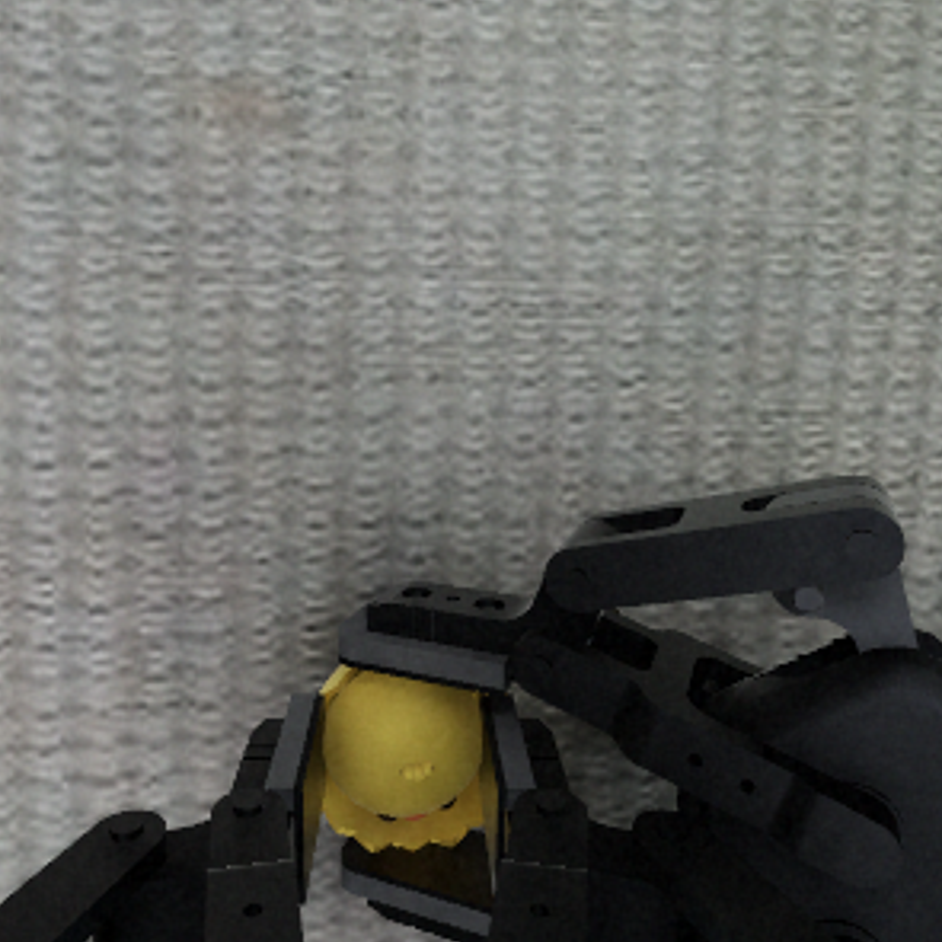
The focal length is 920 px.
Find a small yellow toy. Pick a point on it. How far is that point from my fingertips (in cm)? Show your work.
Where the fingertips would meet: at (401, 752), depth ~ 18.8 cm
Small yellow toy: at (400, 723), depth ~ 17.8 cm
Forward = object depth - fingertip depth = 17.8 - 18.8 = -1.0 cm
Right of the fingertips ~ 0.0 cm
Down from the fingertips ~ -1.0 cm
Straight-line distance = sqrt(forward**2 + right**2 + down**2) = sqrt((-1.0)**2 + 0.0**2 + (-1.0)**2) = 1.4 cm
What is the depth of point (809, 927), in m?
0.122
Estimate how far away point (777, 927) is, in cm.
12.2
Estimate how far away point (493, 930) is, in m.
0.115
